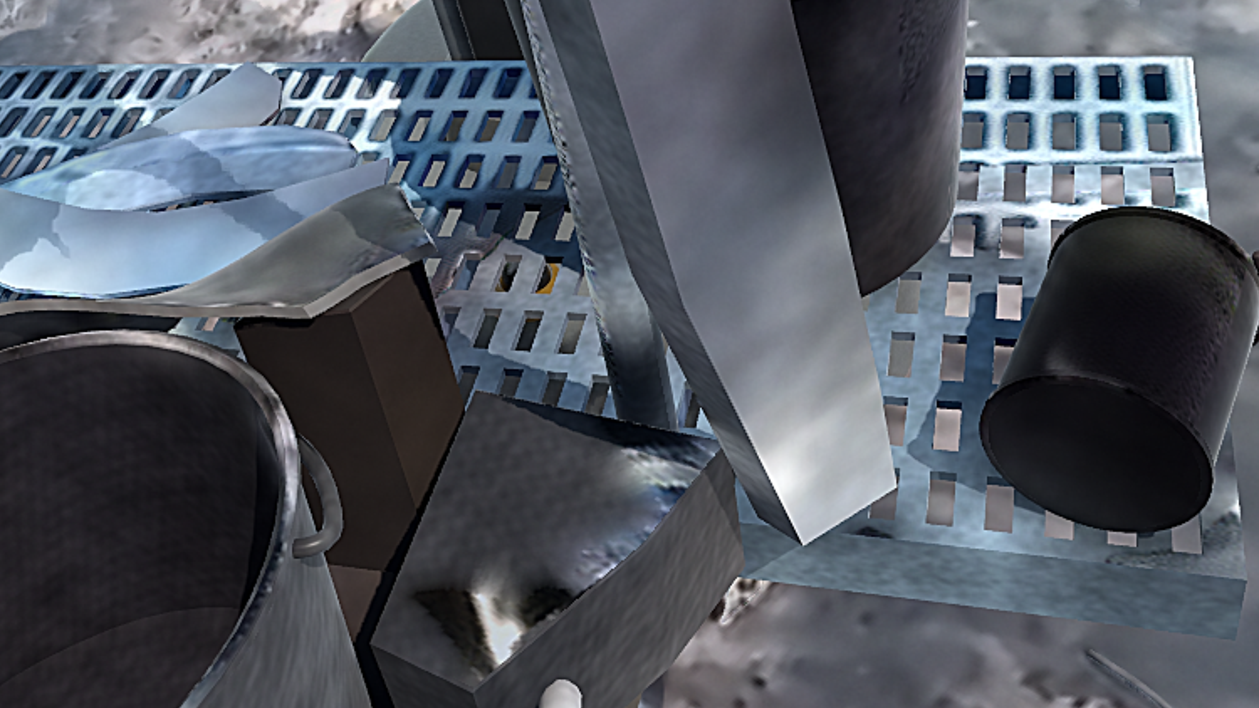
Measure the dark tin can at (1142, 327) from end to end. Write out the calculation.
Actual span ≈ 11.6 cm
Opposite edges: (1071, 521), (1184, 215)
Span in the image = √((1184 − 1071)² + (521 − 215)²) = 326 px
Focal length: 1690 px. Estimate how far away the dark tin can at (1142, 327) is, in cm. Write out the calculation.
Distance from the camera = focal length × actual span ÷ span in the image = 1690 × 11.6 ÷ 326 = 60.1 cm
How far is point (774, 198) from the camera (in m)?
0.48
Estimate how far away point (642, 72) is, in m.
0.41
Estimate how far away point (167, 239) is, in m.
0.84
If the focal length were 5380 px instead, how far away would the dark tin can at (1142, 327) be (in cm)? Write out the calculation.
Distance from the camera = focal length × actual span ÷ span in the image = 5380 × 11.6 ÷ 326 = 191.4 cm
